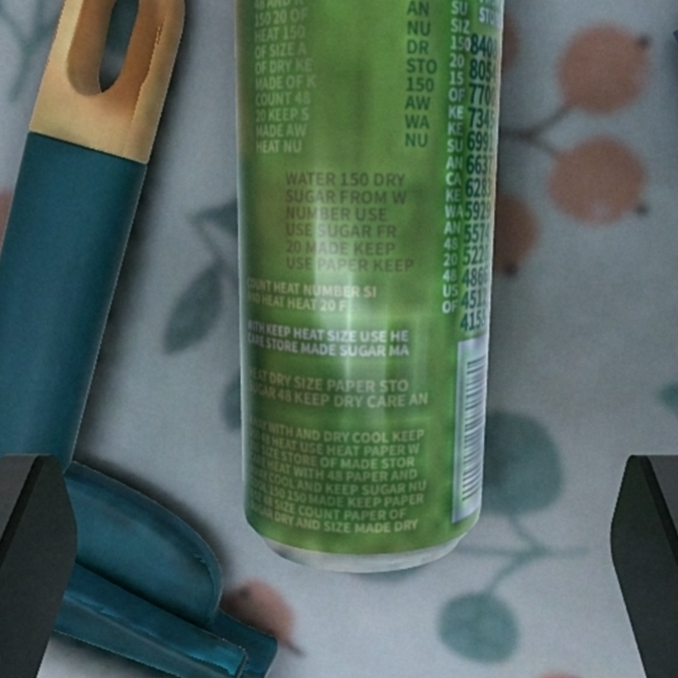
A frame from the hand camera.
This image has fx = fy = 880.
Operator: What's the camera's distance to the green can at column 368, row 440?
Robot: Depth: 17.9 cm.
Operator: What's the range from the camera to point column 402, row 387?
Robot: Around 17.8 cm.
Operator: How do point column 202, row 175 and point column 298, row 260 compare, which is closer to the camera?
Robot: Pretty sure it's point column 298, row 260.
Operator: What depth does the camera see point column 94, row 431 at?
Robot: That's 24.9 cm.
